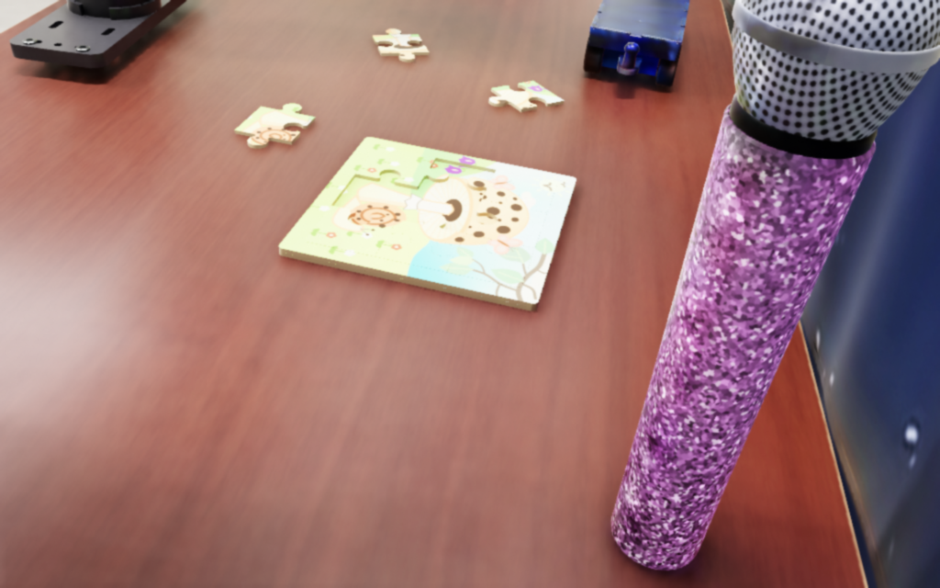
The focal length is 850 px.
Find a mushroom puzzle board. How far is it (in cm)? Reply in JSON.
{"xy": [454, 201], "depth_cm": 52.3}
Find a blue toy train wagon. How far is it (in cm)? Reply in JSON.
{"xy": [612, 42], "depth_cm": 68.0}
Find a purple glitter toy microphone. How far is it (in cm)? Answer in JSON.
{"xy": [755, 193], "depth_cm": 22.6}
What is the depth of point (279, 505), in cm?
33.3
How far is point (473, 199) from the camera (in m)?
0.527
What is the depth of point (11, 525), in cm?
31.5
